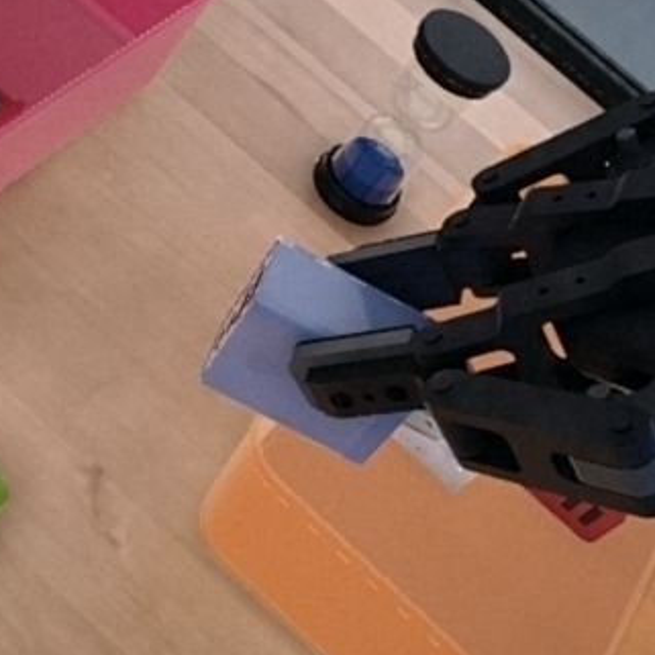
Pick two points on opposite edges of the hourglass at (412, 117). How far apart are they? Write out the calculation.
Real span ≈ 11.0 cm
Edges: (339, 216), (483, 24)
Span in the image = sqrt((483 - 339)^2 + (216 - 24)^2) = 240 px
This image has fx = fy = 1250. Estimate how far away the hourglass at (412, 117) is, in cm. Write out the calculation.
Depth = focal length * real span / span in the image = 1250 * 11.0 / 240 = 57.3 cm
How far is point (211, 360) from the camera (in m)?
0.368
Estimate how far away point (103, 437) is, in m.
0.469
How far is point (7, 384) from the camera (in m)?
0.464
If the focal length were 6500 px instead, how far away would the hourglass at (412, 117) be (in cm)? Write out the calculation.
Depth = focal length * real span / span in the image = 6500 * 11.0 / 240 = 297.9 cm
